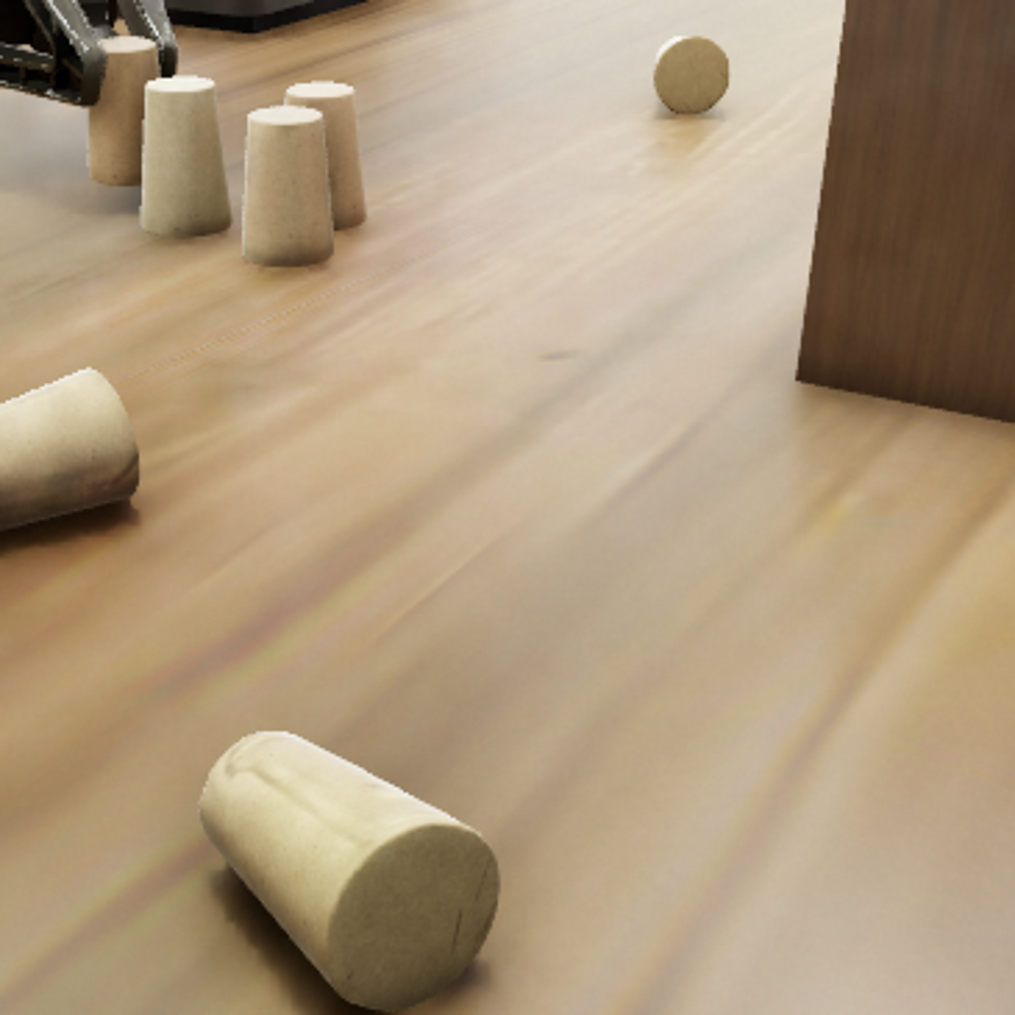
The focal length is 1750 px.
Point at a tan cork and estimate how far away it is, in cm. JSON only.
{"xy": [59, 435], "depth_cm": 26.4}
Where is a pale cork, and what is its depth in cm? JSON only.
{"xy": [173, 173], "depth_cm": 39.7}
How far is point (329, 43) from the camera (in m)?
0.60
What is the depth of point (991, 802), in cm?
20.5
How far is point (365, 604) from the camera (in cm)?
24.9
